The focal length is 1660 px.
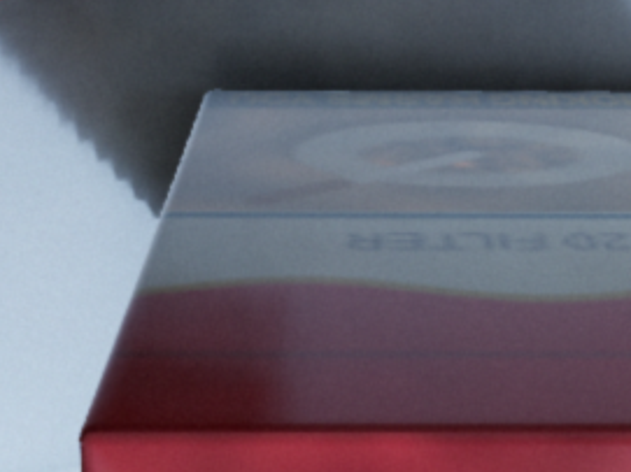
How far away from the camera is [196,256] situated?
13.2 cm

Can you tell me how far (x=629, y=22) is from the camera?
181mm

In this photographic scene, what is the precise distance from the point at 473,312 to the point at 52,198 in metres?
0.081

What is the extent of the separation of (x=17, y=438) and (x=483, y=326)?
0.096m

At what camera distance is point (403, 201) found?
0.145m

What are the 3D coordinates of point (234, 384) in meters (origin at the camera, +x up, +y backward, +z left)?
(-0.010, -0.108, 0.005)

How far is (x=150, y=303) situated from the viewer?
0.400ft

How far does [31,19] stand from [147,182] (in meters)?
0.022

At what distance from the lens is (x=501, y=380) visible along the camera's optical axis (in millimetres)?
108

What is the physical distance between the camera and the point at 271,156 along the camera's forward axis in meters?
0.158

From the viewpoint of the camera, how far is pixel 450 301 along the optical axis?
0.122 meters

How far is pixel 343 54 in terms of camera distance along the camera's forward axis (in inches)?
7.20

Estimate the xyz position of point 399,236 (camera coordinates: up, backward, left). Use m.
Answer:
(0.000, -0.136, -0.007)

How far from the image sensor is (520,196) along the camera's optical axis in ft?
0.479

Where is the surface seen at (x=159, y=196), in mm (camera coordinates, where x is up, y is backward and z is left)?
(4, -189, 18)
